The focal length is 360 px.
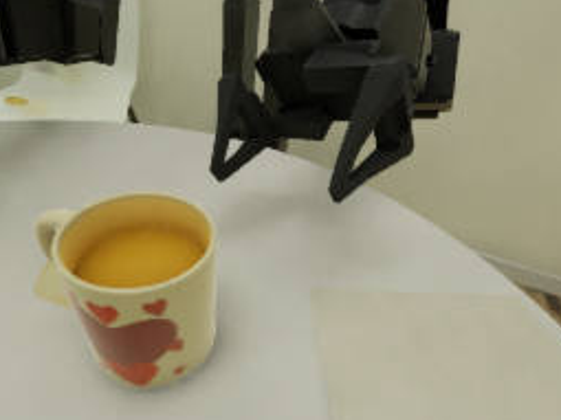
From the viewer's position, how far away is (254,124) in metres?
0.305

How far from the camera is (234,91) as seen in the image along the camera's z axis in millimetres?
282

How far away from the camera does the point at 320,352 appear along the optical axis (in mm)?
257

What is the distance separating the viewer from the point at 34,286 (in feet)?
0.910

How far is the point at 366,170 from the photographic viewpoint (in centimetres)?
23.1

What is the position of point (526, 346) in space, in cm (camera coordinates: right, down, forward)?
(20.6, 11.6, 28.0)

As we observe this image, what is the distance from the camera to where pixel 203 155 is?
46.8 centimetres

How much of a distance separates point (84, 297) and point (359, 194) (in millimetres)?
334

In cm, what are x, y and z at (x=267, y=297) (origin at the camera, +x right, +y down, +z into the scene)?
(-0.9, 7.7, 29.3)

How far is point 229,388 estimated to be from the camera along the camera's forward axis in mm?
229

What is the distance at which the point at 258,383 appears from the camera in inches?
9.18

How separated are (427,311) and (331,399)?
124mm

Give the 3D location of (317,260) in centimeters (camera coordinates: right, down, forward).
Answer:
(3.8, 5.2, 33.6)

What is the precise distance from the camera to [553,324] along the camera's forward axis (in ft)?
0.999
